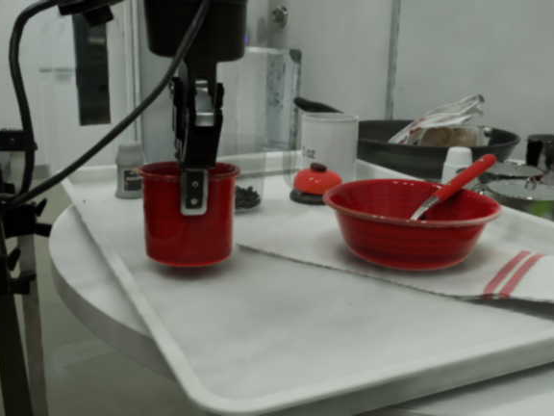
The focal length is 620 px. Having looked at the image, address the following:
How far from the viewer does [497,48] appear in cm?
129.6

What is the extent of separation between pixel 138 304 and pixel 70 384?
1.432 metres

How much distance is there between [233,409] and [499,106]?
45.48 inches

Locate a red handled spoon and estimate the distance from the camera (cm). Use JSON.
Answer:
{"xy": [484, 165], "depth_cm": 64.7}

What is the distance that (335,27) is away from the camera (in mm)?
1650

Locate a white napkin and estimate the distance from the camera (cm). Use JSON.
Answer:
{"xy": [529, 273], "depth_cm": 54.3}

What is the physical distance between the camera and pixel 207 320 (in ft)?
1.543

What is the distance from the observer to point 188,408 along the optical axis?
1.622 metres

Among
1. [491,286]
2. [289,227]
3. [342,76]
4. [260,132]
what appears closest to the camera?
[491,286]

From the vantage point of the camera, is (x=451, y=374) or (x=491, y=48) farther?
(x=491, y=48)

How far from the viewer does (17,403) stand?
0.583 metres

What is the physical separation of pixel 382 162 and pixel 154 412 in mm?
988

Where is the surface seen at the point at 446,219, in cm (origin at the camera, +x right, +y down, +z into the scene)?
(17.5, 1.1, 64.6)

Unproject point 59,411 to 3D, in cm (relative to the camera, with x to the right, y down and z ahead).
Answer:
(-55.9, 52.2, 159.4)

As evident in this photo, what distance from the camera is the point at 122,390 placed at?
66.80 inches

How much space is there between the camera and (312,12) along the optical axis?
1.708 metres

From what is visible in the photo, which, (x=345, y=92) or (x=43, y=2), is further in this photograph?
(x=345, y=92)

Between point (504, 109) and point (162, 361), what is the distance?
3.499 feet

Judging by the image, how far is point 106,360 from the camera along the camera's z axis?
184.9 centimetres
